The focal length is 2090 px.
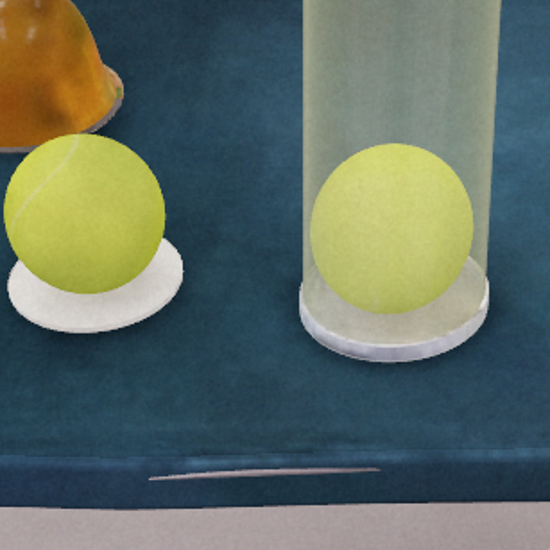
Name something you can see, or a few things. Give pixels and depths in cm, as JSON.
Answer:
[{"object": "orange snack cup", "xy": [31, 47], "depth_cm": 93.4}, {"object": "transparent canister", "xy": [398, 264], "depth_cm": 77.6}, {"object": "tennis ball", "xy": [110, 205], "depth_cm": 80.8}]

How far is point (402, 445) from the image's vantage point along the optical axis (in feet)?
2.498

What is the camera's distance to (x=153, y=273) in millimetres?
855

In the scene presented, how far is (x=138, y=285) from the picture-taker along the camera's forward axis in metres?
0.849

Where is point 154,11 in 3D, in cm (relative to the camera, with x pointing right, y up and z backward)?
(-6.0, 13.3, -104.7)

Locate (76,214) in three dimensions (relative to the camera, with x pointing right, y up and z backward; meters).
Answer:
(-0.077, 0.024, -0.805)

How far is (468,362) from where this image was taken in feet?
2.614

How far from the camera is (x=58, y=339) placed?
2.714 ft

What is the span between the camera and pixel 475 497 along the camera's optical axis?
2.524 ft

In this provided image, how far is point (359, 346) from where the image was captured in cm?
79.9

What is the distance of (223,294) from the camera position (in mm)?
844
